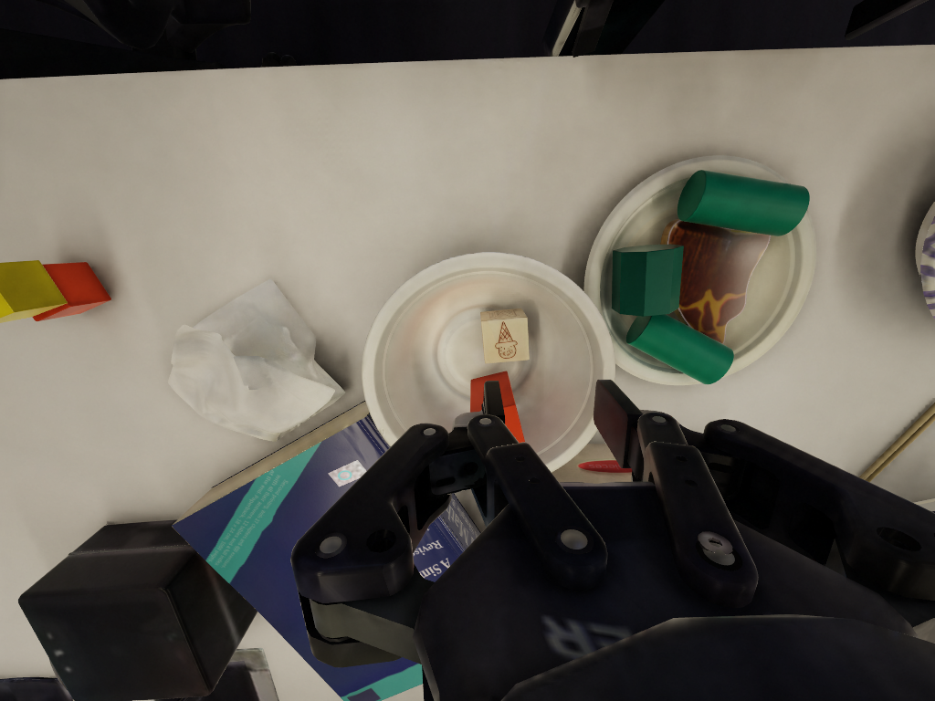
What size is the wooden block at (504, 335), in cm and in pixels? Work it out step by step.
Physical size ≈ 3.0 cm
Edges: (482, 337), (528, 333)
Size in the image = √((528 − 482)² + (337 − 333)²) = 46 px
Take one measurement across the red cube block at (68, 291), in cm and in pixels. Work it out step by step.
Physical size ≈ 3.7 cm
Edges: (63, 262), (72, 314)
Size in the image = √((72 − 63)² + (314 − 262)²) = 53 px
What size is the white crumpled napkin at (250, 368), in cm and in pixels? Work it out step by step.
Physical size ≈ 10.3 cm
Edges: (192, 407), (310, 329)
Size in the image = √((310 − 192)² + (407 − 329)²) = 141 px
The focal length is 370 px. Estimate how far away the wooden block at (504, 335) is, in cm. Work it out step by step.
Distance from the camera = focal length × physical size / size in the image = 370 × 3.0 / 46 = 24.1 cm
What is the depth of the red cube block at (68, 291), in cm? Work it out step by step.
Distance from the camera = focal length × physical size / size in the image = 370 × 3.7 / 53 = 25.8 cm
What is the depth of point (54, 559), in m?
0.35
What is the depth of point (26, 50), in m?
0.45
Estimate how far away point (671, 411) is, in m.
0.29
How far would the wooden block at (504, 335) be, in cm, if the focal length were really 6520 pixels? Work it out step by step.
Distance from the camera = focal length × physical size / size in the image = 6520 × 3.0 / 46 = 425.2 cm
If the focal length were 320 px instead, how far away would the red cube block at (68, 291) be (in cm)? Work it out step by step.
Distance from the camera = focal length × physical size / size in the image = 320 × 3.7 / 53 = 22.3 cm
